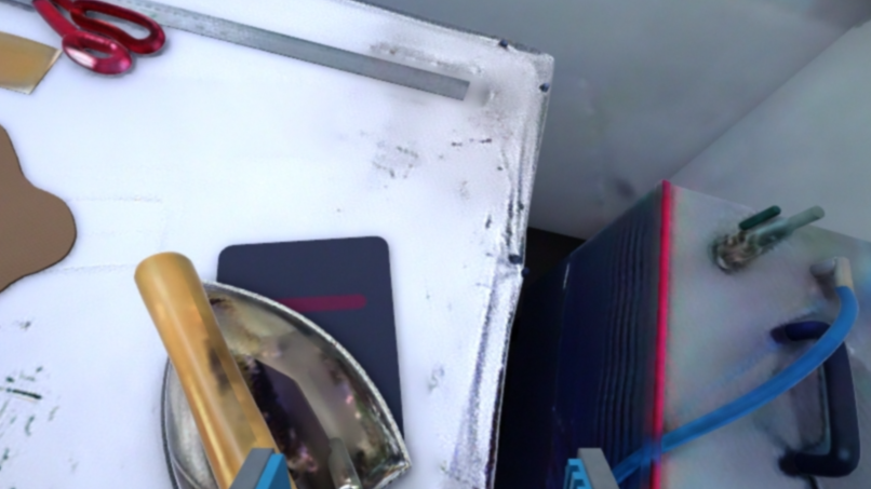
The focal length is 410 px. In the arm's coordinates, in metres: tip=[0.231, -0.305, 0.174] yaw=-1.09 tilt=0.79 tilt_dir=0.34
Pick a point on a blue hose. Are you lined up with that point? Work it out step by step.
Blue hose: pixel (711, 421)
Going straight down, the gripper lands at: (396, 441)
Offset right in the picture ~ 0.236 m
Offset up in the picture ~ 0.016 m
Picture right, in the arm's axes = (cos(yaw), sin(yaw)) = (cos(-1.09), sin(-1.09)) = (0.462, -0.887)
Picture up, in the arm's axes = (-sin(yaw), cos(yaw)) = (0.887, 0.462)
Move = offset right * picture right + offset up * picture up = 0.236 * (0.462, -0.887) + 0.016 * (0.887, 0.462) = (0.123, -0.202) m
Target = tip + move = (0.231, -0.305) + (0.123, -0.202) = (0.354, -0.507) m
Length of the move = sqrt(0.123**2 + (-0.202)**2) = 0.237 m
Lined up (within 0.02 m)? 0.237 >= 0.02, so no
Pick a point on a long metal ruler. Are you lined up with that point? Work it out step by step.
Long metal ruler: pixel (447, 85)
Going straight down, the gripper lands at: (396, 441)
Offset right in the picture ~ 0.040 m
Offset up in the picture ~ 0.363 m
Picture right, in the arm's axes = (cos(yaw), sin(yaw)) = (cos(-1.09), sin(-1.09)) = (0.462, -0.887)
Picture up, in the arm's axes = (-sin(yaw), cos(yaw)) = (0.887, 0.462)
Move = offset right * picture right + offset up * picture up = 0.040 * (0.462, -0.887) + 0.363 * (0.887, 0.462) = (0.340, 0.132) m
Target = tip + move = (0.231, -0.305) + (0.340, 0.132) = (0.571, -0.173) m
Length of the move = sqrt(0.340**2 + 0.132**2) = 0.365 m
Lined up (within 0.02 m)? 0.365 >= 0.02, so no
